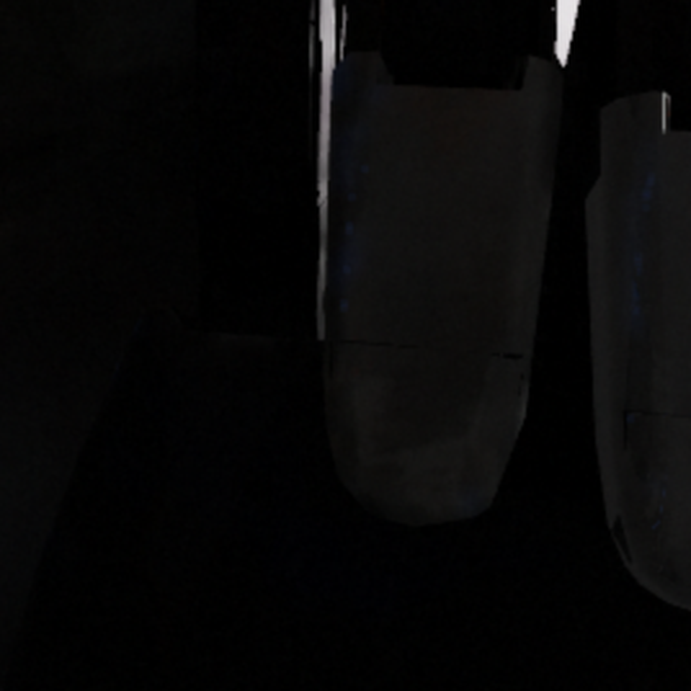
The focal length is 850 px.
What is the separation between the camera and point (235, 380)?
0.309 feet

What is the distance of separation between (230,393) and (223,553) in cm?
1.8

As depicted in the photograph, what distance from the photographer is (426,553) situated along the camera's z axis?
0.083 meters

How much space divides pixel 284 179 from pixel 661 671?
6.7 centimetres

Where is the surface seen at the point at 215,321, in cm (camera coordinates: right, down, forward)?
(-1.7, -0.3, 10.8)

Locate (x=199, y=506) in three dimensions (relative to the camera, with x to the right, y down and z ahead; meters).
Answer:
(-0.014, 0.016, 0.086)

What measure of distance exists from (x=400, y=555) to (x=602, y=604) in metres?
0.018

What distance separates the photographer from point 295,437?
89 millimetres

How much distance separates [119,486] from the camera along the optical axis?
0.089m

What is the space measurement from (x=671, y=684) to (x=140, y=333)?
0.066 metres

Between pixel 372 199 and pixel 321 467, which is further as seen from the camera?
pixel 321 467

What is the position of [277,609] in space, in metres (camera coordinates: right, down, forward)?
(-0.006, 0.024, 0.079)

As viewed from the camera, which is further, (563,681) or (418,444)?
(563,681)

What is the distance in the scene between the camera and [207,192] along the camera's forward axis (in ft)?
0.357

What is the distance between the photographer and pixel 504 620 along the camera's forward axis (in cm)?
7.9

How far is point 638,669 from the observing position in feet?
0.249

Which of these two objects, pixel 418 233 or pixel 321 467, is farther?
pixel 321 467

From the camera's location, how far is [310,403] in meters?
0.092

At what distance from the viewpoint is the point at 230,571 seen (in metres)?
0.081
